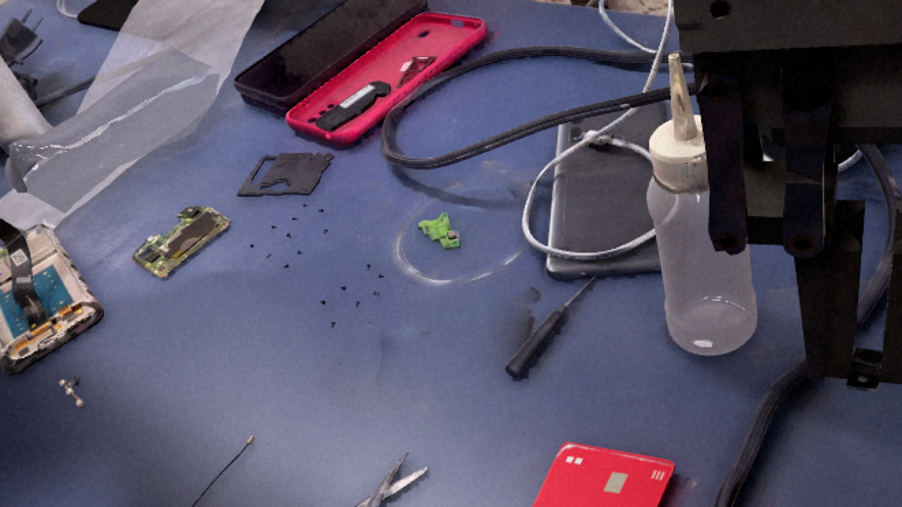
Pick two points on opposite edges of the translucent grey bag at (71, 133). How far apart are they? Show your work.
Actual span ≈ 17.6 cm
Edge pixels: (6, 176), (192, 57)
Span in the image = √((192 - 6)² + (176 - 57)²) = 221 px
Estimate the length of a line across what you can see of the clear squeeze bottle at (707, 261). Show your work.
Actual span ≈ 3.9 cm
Edge pixels: (661, 269), (750, 255)
Span in the image = √((750 - 661)² + (269 - 255)²) = 90 px
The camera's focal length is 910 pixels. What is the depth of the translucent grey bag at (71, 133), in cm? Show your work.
Depth = focal length × actual span / span in the image = 910 × 17.6 / 221 = 72.5 cm
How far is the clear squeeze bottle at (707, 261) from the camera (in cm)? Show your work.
Depth = focal length × actual span / span in the image = 910 × 3.9 / 90 = 39.4 cm
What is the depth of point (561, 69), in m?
0.661
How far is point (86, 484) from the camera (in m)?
0.499
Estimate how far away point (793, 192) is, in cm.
23.0
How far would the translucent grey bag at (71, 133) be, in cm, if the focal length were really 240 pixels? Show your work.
Depth = focal length × actual span / span in the image = 240 × 17.6 / 221 = 19.1 cm
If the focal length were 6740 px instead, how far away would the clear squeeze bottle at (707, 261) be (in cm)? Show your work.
Depth = focal length × actual span / span in the image = 6740 × 3.9 / 90 = 292.1 cm
